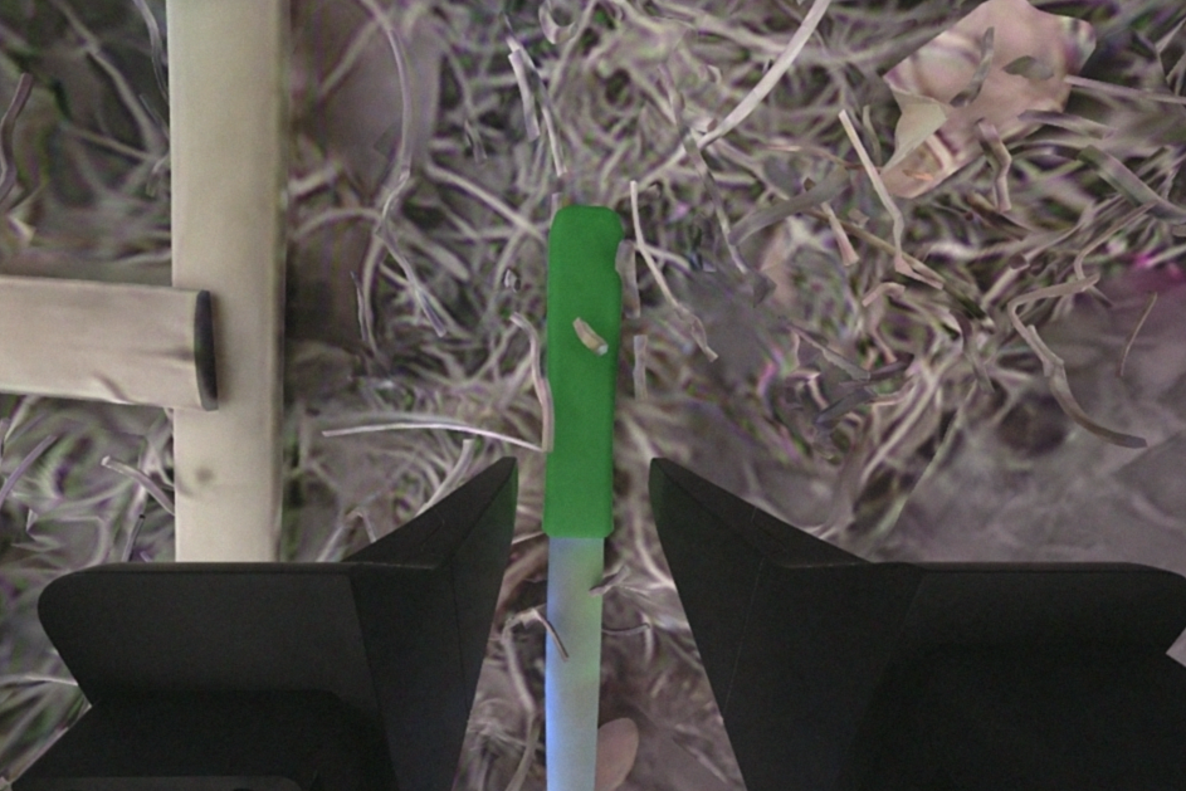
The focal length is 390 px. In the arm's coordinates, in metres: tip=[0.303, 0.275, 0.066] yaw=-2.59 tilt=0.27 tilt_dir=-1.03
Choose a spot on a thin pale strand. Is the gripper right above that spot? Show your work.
Thin pale strand: pixel (376, 425)
Spot straight below the gripper: (580, 464)
Gap right in the picture ≈ -0.066 m
Gap up in the picture ≈ 0.010 m
Picture right, in the arm's axes = (cos(yaw), sin(yaw)) = (cos(-2.59), sin(-2.59)) = (-0.852, -0.524)
Picture up, in the arm's axes = (-sin(yaw), cos(yaw)) = (0.524, -0.852)
Move = gap right * picture right + gap up * picture up = -0.066 * (-0.852, -0.524) + 0.010 * (0.524, -0.852) = (0.061, 0.026) m
New position = tip + move = (0.303, 0.275) + (0.061, 0.026) = (0.364, 0.301) m
Length of the move = sqrt(0.061^2 + 0.026^2) = 0.066 m
Lined up (within 0.02 m)? 0.066 >= 0.02, so no
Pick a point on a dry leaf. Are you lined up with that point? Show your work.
Dry leaf: pixel (930, 147)
Spot straight below the gripper: (580, 464)
Gap right in the picture ≈ 0.108 m
Gap up in the picture ≈ 0.100 m
Picture right, in the arm's axes = (cos(yaw), sin(yaw)) = (cos(-2.59), sin(-2.59)) = (-0.852, -0.524)
Picture up, in the arm's axes = (-sin(yaw), cos(yaw)) = (0.524, -0.852)
Move = gap right * picture right + gap up * picture up = 0.108 * (-0.852, -0.524) + 0.100 * (0.524, -0.852) = (-0.040, -0.142) m
New position = tip + move = (0.303, 0.275) + (-0.040, -0.142) = (0.263, 0.133) m
Length of the move = sqrt((-0.040)^2 + (-0.142)^2) = 0.148 m
Lined up (within 0.02 m)? 0.148 >= 0.02, so no
